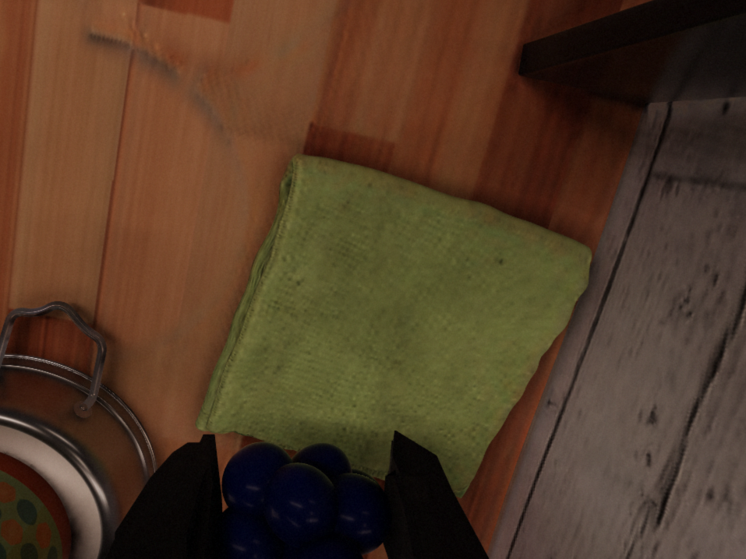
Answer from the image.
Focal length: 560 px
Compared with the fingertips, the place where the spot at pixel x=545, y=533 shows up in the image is lower.
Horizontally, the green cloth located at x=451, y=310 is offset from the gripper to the right.
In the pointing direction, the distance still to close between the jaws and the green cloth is 6 cm.
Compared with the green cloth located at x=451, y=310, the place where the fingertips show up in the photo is lower.
